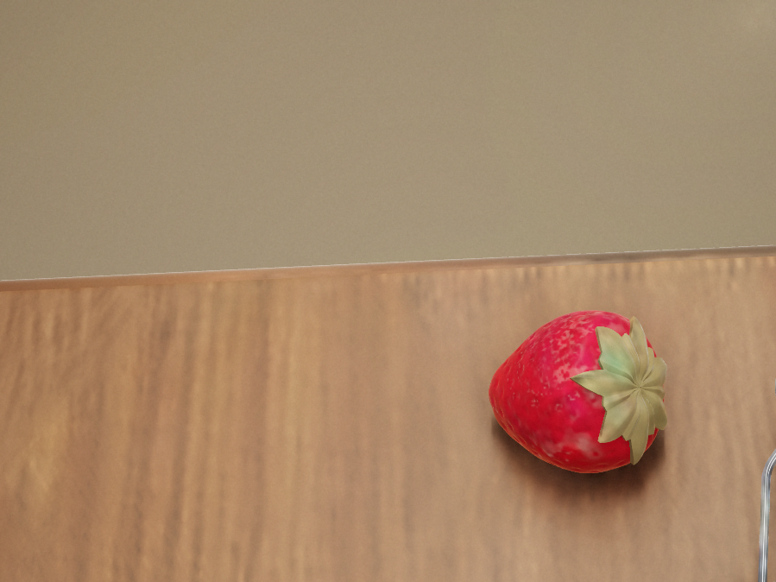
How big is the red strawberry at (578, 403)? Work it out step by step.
Physical size ≈ 4.1 cm
Edges: (531, 453), (644, 334)
Size in the image = √((644 - 531)² + (453 - 334)²) = 164 px
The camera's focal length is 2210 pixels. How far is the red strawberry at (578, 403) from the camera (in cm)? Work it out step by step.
Depth = focal length × physical size / size in the image = 2210 × 4.1 / 164 = 55.2 cm
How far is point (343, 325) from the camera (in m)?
0.600
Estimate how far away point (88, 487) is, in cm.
56.8
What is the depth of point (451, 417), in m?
0.577
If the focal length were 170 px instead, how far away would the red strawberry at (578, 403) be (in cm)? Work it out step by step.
Depth = focal length × physical size / size in the image = 170 × 4.1 / 164 = 4.2 cm
